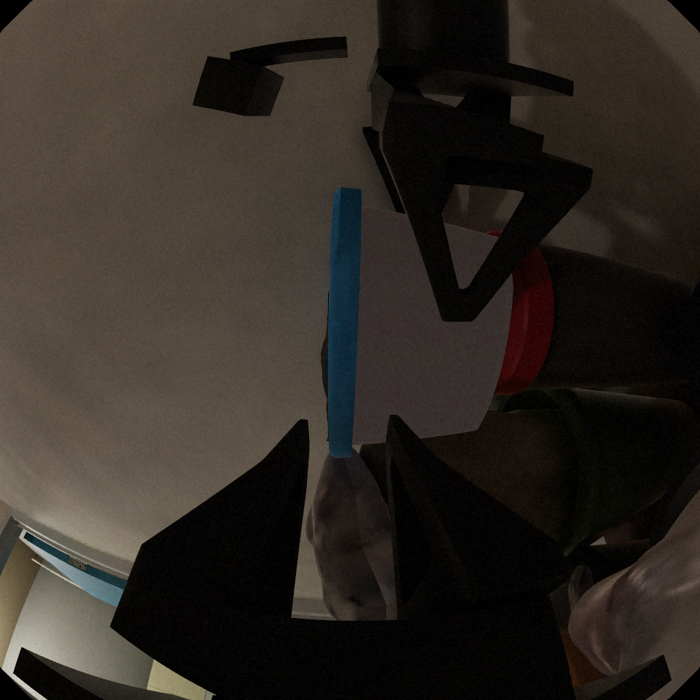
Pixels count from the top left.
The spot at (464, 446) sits 21.3 cm from the camera.
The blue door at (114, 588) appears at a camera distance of 72.1 cm.
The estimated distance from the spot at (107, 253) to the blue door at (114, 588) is 123.0 cm.
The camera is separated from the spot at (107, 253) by 22.4 cm.
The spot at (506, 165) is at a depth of 7.9 cm.
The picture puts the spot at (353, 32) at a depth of 14.2 cm.
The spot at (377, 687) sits 2.6 cm from the camera.
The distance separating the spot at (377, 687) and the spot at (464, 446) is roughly 20.3 cm.
